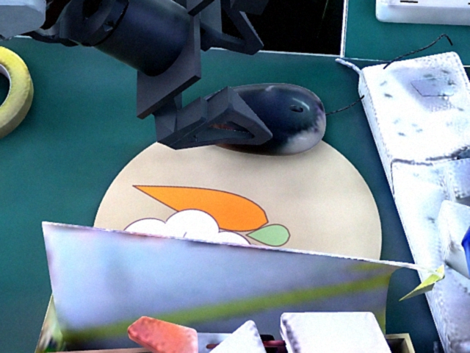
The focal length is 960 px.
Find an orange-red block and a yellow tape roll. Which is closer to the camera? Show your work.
Orange-red block: at (150, 327), depth ≈ 59.1 cm
Yellow tape roll: at (8, 115), depth ≈ 82.2 cm
Compare the depths: 59.1 < 82.2
Closer: orange-red block
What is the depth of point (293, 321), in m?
0.58
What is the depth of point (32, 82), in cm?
85.8
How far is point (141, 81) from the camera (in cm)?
71.7
